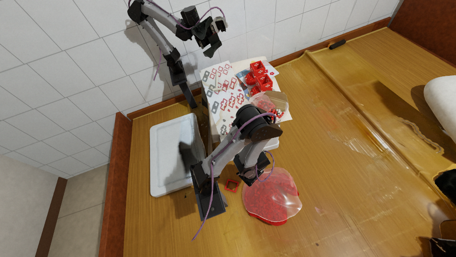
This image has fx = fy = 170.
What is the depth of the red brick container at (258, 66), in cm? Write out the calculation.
Actual span ≈ 13.2 cm
Edge pixels: (245, 81), (262, 63)
Span in pixels = √((262 − 245)² + (81 − 63)²) = 25 px
Distance from the camera = focal length × actual span / span in pixels = 170 × 13.2 / 25 = 89.8 cm
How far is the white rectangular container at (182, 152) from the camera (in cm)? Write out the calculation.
Actual span ≈ 38.1 cm
Edge pixels: (150, 161), (204, 147)
Span in pixels = √((204 − 150)² + (161 − 147)²) = 56 px
Distance from the camera = focal length × actual span / span in pixels = 170 × 38.1 / 56 = 115.7 cm
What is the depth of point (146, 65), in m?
1.205
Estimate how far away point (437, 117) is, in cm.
99.9
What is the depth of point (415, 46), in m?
1.387
